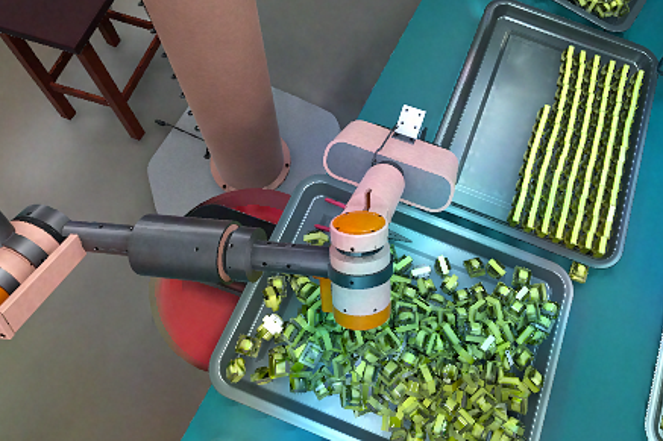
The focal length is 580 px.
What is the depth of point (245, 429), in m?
0.658
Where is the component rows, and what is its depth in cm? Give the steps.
Position in the image: (597, 247)
Opposite edges: (543, 142), (624, 162)
Size in pixels = √((624 − 543)² + (162 − 142)²) = 83 px
Actual size ≈ 11.9 cm
Depth = focal length × actual size ÷ size in pixels = 580 × 11.9 ÷ 83 = 83.2 cm
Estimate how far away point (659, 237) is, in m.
0.814
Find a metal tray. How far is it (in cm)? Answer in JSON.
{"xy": [633, 5], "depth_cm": 97.0}
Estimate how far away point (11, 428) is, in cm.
125.8
